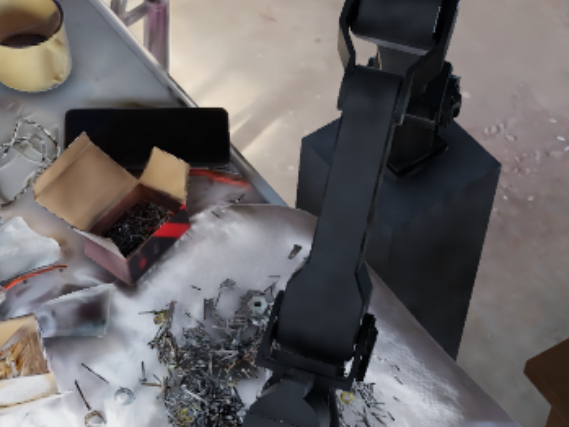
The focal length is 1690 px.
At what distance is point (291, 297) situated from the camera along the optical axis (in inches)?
50.69

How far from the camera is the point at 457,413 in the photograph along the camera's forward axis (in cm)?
148.5

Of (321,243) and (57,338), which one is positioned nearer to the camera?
(321,243)

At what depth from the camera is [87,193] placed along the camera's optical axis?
157.2 centimetres

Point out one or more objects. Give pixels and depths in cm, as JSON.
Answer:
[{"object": "yellow enamel mug", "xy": [44, 51], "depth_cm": 164.6}, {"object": "red-black box", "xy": [75, 188], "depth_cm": 157.1}]

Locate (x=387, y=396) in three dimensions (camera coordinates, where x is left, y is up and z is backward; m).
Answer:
(-0.090, -0.160, -1.492)

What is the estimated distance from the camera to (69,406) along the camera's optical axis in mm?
1468

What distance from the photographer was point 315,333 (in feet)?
4.22

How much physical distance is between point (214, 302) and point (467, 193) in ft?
0.94

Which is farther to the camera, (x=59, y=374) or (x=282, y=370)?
(x=59, y=374)

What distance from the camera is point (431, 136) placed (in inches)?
63.97

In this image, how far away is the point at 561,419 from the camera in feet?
6.81

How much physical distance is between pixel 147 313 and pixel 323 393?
30.6cm

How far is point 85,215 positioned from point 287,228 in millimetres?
192

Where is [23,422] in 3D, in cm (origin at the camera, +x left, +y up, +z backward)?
(22.5, -18.0, -145.5)

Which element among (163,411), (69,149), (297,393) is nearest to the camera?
(297,393)

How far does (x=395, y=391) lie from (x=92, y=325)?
0.28 meters

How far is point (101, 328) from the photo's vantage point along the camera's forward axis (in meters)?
1.51
